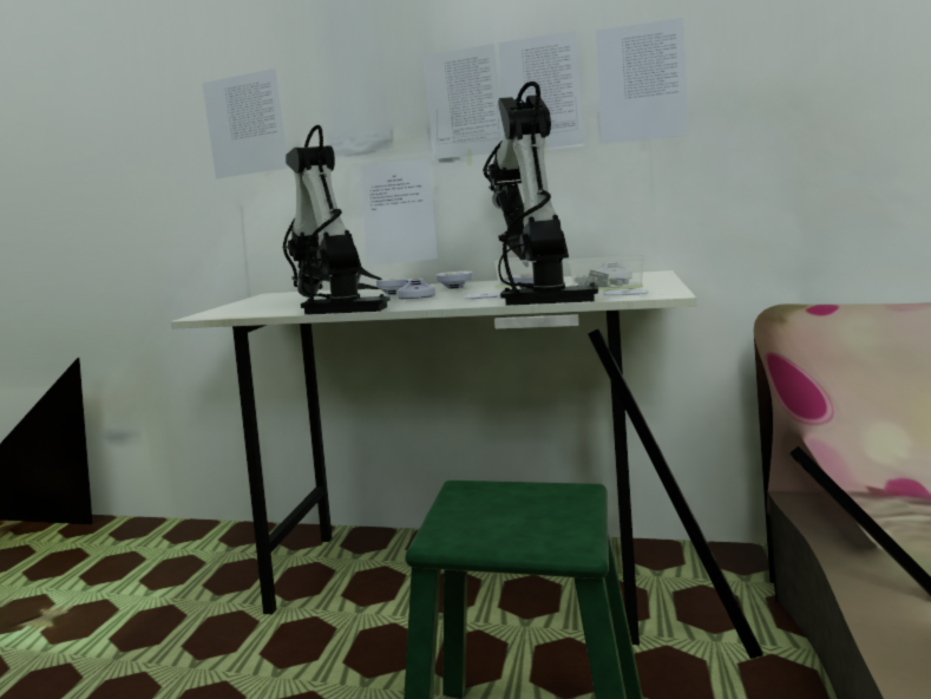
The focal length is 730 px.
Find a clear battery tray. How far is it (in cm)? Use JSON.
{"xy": [629, 272], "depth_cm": 162.4}
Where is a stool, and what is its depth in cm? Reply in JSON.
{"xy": [559, 534], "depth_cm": 112.2}
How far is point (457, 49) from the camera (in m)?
2.029
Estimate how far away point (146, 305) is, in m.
2.400
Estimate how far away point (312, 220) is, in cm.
188.2
